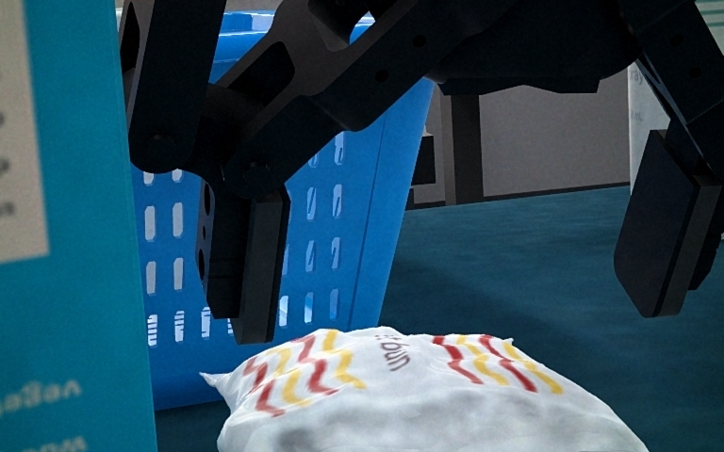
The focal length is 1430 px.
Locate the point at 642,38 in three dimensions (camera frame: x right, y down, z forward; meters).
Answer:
(0.051, -0.034, 0.260)

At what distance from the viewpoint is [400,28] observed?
9.66 inches

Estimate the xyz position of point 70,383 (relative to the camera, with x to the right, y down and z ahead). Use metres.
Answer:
(-0.029, 0.016, 0.144)

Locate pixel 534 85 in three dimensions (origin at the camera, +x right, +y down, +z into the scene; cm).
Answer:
(3.2, -2.6, 26.9)

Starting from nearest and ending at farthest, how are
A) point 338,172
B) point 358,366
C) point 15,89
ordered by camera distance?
point 15,89
point 358,366
point 338,172

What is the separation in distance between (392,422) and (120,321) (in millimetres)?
160

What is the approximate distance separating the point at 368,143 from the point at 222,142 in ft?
0.45

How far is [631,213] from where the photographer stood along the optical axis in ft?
1.05

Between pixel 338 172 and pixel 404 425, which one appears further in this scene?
pixel 338 172

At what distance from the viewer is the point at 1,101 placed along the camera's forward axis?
13.7 centimetres

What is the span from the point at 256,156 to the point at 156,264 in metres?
0.14

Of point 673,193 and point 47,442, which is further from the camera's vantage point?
point 673,193

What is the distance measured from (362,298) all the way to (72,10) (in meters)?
0.28

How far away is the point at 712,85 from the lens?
27.0cm

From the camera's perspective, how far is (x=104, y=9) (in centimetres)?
14.2

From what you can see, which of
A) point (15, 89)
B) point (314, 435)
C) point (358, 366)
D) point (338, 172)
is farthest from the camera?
point (338, 172)

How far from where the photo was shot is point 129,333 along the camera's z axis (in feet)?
0.48

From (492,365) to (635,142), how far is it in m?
0.30

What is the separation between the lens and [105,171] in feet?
0.47

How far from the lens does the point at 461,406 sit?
0.30m

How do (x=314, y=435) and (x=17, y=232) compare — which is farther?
(x=314, y=435)

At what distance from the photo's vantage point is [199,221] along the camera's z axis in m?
0.29

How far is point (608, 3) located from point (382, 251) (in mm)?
165
